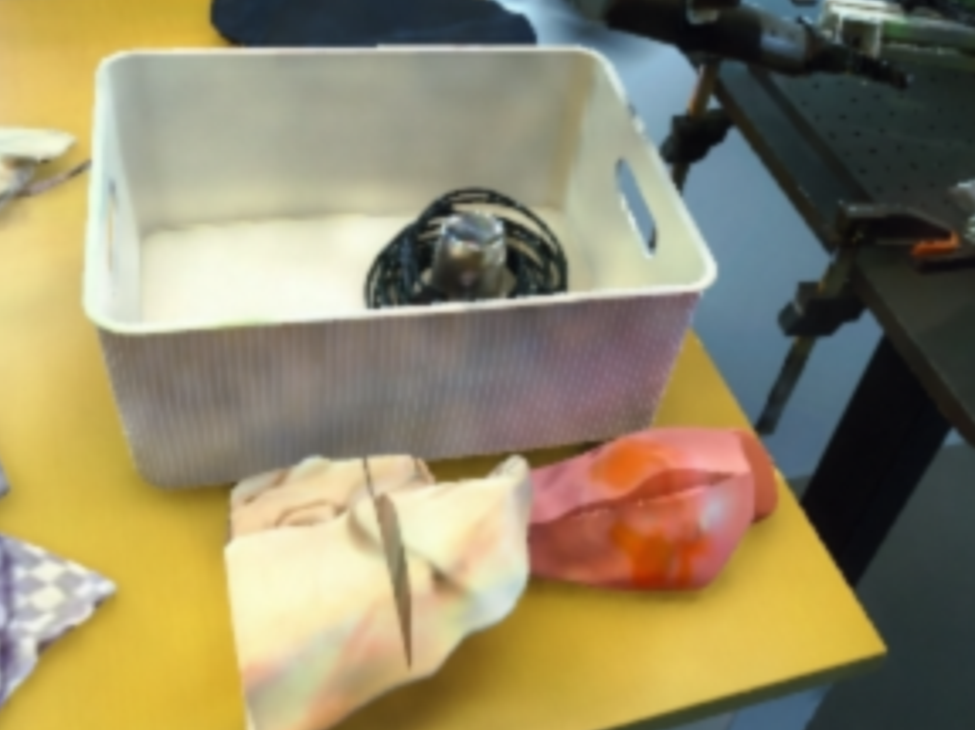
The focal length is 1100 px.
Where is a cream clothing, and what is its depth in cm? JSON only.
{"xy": [365, 585], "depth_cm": 57.7}
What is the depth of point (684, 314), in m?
0.711
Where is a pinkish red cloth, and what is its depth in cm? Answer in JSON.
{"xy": [701, 483], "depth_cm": 70.2}
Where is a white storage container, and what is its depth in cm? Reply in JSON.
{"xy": [215, 392], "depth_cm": 65.8}
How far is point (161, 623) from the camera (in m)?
0.656
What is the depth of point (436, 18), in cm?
119.5
